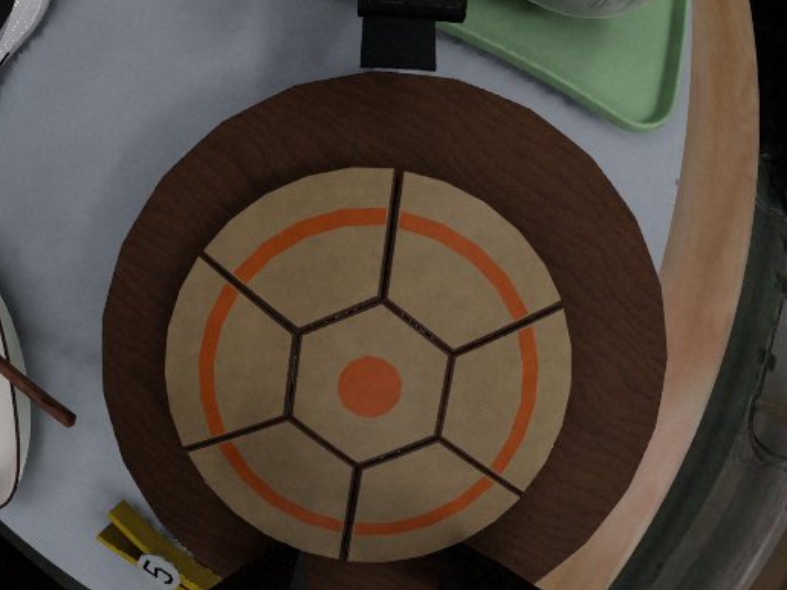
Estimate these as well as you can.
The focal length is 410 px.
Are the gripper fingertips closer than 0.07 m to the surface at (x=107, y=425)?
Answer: Nope
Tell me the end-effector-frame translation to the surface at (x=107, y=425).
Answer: 0.145 m left / 0.023 m up / 0.061 m forward
